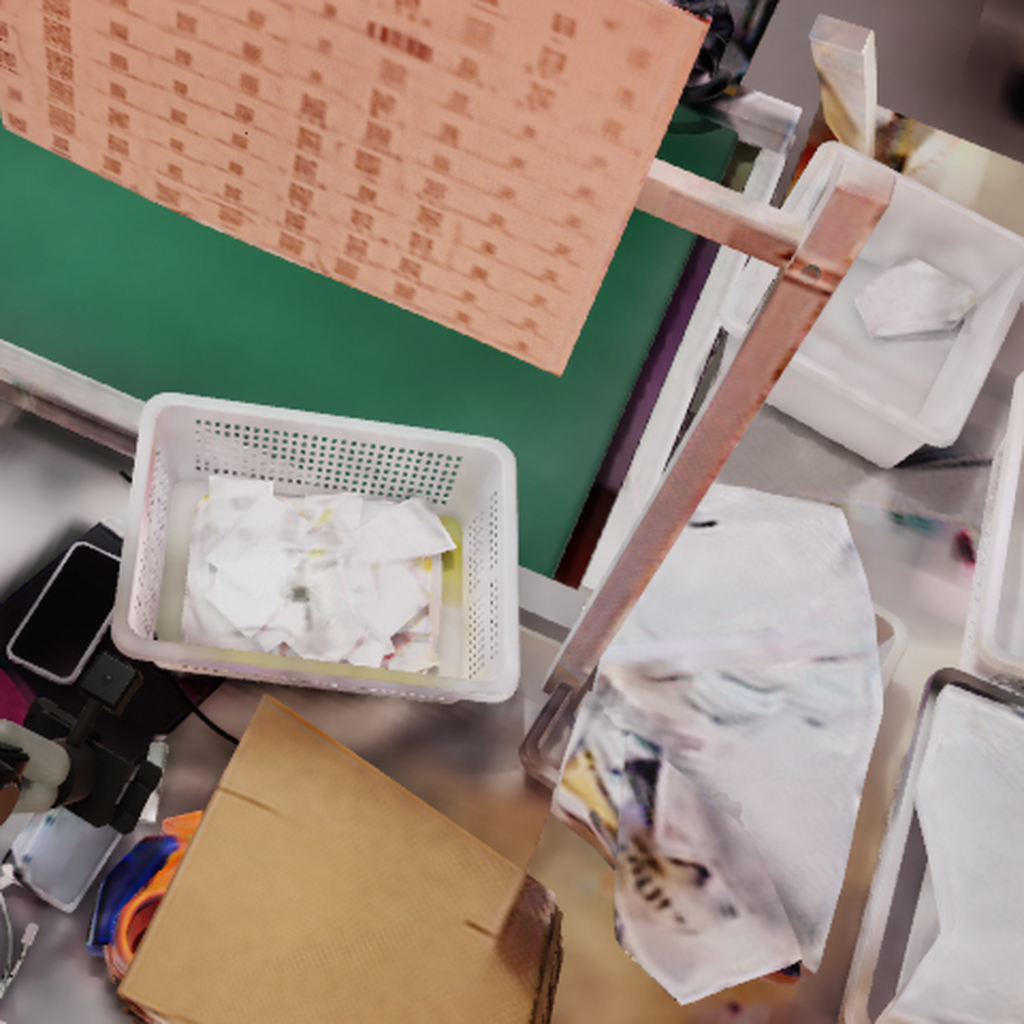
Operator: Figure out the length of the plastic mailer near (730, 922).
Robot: 0.24 m
